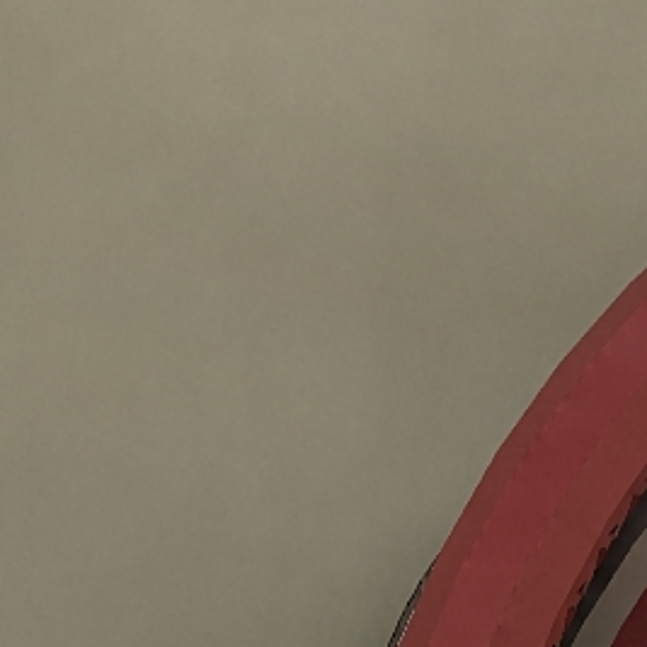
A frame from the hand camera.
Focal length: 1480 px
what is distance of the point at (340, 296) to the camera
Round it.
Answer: approx. 6 in
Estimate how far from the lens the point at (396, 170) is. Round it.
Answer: approx. 6 in
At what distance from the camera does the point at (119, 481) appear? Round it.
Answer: approx. 6 in
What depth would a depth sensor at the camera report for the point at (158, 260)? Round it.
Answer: approx. 6 in
